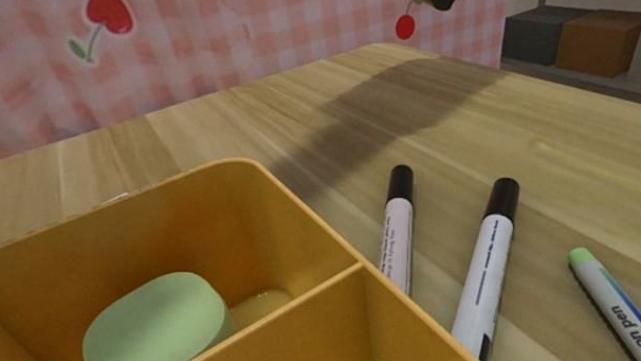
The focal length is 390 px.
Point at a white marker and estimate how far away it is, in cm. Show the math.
Position in the image: (489, 284)
Opposite edges: (464, 285), (501, 292)
Apparent size = sqrt((501 - 464)**2 + (292 - 285)**2) = 38 px
Real size ~ 1.6 cm
Distance from the camera = focal length * real size / apparent size = 390 * 1.6 / 38 = 16.4 cm
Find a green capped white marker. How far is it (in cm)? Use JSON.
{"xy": [640, 332], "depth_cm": 15.3}
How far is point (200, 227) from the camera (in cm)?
17.1
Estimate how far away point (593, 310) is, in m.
0.178
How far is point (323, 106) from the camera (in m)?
0.410
